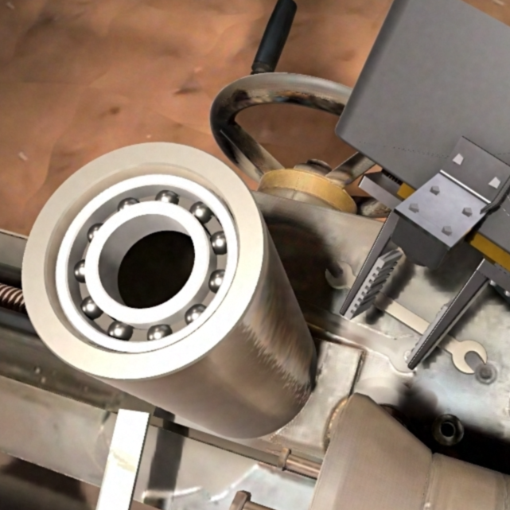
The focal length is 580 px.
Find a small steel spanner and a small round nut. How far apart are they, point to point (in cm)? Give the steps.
Small steel spanner: pixel (454, 351), depth ≈ 36.8 cm
Small round nut: pixel (450, 419), depth ≈ 35.4 cm
Offset in the image plane ≈ 4.1 cm
Depth offset = 36.8 − 35.4 = 1.4 cm
Distance = √(offset in the image plane² + depth offset²) = √(4.1² + 1.4²) = 4.3 cm
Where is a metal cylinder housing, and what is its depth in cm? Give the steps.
Location: (220, 383)
Edges: (133, 395), (234, 171)
Apparent size = √((234 − 133)² + (395 − 171)²) = 246 px
True size ≈ 9.0 cm
Depth = focal length × true size ÷ apparent size = 580 × 9.0 ÷ 246 = 21.2 cm
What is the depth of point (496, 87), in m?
0.229
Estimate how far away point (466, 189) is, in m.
0.242
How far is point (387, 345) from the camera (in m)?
0.381
